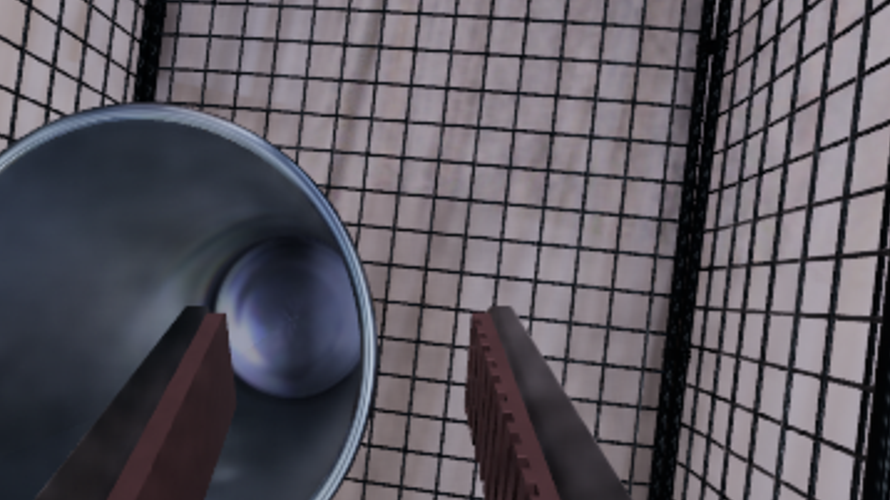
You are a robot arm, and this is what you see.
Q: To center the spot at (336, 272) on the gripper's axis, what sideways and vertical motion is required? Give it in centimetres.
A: Left 0.9 cm, down 3.0 cm.
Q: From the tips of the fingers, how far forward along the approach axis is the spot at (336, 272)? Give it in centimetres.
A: About 10.2 cm.
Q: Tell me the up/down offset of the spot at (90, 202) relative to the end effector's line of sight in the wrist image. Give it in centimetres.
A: Up 1.7 cm.
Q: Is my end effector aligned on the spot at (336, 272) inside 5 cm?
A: Yes.
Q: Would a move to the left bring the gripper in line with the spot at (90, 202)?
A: Yes.
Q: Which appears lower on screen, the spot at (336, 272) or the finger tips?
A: The finger tips.
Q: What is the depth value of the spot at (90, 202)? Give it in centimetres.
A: About 13.0 cm.
